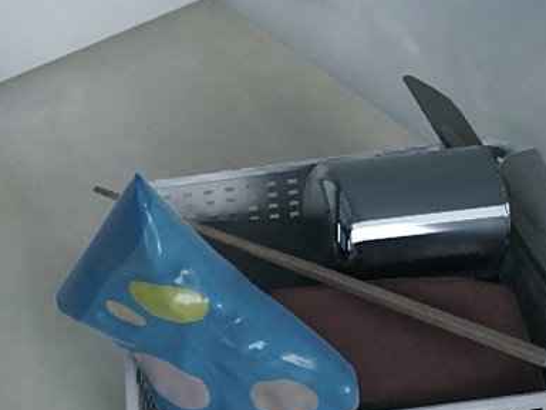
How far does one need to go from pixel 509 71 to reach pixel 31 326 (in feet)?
1.031

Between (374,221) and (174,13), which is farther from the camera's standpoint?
(174,13)

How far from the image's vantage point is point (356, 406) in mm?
392

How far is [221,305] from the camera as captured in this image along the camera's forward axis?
377 mm

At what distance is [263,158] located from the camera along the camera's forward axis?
0.678m

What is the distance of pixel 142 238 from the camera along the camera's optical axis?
362mm

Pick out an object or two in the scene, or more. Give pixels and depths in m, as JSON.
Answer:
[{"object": "blue snack bag", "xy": [232, 352], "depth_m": 0.387}, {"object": "wooden chopstick", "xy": [413, 309], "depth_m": 0.423}]

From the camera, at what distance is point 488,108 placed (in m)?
0.616

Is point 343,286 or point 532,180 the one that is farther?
point 532,180

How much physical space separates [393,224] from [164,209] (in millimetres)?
122

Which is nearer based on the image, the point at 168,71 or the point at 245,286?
the point at 245,286

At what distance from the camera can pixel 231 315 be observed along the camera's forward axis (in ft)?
1.254

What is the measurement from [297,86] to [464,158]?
29.3 cm

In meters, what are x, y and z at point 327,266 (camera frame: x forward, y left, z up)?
(0.457, -0.025, -0.028)

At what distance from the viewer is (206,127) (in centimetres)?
71.0

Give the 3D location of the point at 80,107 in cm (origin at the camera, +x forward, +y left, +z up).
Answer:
(73.9, 14.4, 7.3)

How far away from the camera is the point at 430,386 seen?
0.418m

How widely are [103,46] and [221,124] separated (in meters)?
0.154
